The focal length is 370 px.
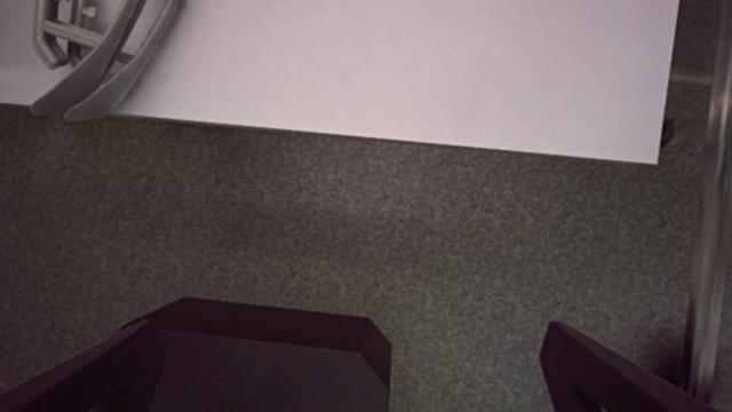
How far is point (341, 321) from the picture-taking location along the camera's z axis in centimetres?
86.6

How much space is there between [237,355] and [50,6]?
0.62m

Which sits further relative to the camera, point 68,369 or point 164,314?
point 164,314

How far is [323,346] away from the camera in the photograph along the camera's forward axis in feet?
2.35

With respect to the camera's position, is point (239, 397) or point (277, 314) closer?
point (239, 397)

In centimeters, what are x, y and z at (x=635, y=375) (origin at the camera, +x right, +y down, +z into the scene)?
(4.9, 3.1, 6.6)

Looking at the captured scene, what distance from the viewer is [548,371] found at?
0.304 ft

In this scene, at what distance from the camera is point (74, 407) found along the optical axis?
0.223 feet

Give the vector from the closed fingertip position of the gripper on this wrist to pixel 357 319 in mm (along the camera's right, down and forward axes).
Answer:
(-17, 240, 788)

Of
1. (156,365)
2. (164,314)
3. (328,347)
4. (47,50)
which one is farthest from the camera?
(164,314)

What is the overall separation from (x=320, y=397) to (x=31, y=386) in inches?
28.76

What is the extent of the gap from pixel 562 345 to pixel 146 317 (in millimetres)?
895

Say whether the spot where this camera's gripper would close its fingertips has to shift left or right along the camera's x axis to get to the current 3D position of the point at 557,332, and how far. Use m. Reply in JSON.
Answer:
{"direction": "right", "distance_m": 0.050}

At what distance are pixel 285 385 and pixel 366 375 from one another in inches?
6.34

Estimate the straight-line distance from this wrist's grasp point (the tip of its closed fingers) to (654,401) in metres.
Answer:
0.06

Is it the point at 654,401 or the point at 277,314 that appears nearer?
the point at 654,401

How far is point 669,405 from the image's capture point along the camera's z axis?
0.06 meters

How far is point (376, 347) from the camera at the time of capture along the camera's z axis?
2.623 ft

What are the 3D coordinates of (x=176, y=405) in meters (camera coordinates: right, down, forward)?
(-0.380, 0.401, 0.736)

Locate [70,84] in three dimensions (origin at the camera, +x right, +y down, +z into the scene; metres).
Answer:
(-0.221, -0.091, 0.274)

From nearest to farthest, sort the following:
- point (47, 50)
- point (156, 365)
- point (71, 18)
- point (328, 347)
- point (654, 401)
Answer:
point (654, 401), point (156, 365), point (47, 50), point (71, 18), point (328, 347)

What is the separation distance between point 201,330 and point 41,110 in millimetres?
575

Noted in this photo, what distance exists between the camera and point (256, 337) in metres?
0.73

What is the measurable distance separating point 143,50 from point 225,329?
60.9 centimetres

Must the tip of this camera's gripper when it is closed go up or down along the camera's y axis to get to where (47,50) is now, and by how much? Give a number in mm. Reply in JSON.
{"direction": "up", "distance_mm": 153}

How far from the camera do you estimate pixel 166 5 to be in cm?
30.2

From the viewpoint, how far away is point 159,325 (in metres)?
0.75
